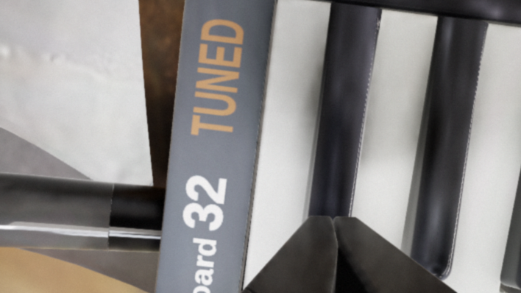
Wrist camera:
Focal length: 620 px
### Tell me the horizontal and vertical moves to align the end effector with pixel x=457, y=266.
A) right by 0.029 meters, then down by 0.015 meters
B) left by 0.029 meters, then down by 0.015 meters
A

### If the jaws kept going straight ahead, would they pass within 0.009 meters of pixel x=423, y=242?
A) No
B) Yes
A

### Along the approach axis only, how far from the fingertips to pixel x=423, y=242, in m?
0.011 meters

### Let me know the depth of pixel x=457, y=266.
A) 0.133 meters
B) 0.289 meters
A

